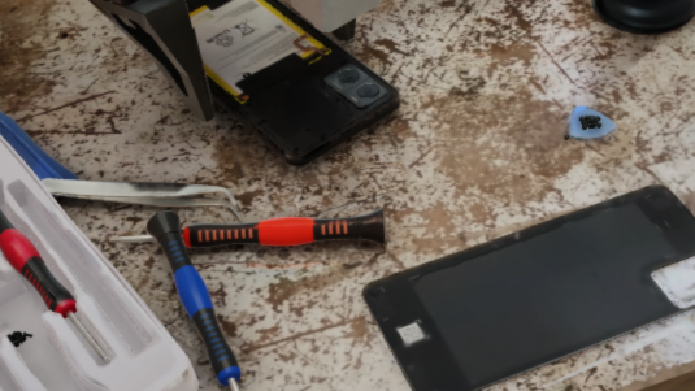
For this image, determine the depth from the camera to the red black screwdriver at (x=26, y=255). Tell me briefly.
The depth is 20.0 inches.

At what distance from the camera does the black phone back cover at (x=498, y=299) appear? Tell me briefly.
Its depth is about 19.5 inches.

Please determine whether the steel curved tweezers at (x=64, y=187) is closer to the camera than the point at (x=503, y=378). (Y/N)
N

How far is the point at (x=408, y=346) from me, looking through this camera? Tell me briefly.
About 18.9 inches.

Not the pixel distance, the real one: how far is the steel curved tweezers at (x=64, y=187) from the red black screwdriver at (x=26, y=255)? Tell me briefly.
Roughly 2.2 inches in a straight line.

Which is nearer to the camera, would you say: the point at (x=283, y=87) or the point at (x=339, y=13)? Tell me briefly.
The point at (x=339, y=13) is the nearer one.

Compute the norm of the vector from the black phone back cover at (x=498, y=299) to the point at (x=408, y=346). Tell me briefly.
Around 1.8 inches.

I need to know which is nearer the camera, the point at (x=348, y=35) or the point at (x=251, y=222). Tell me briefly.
The point at (x=251, y=222), by the look of it.

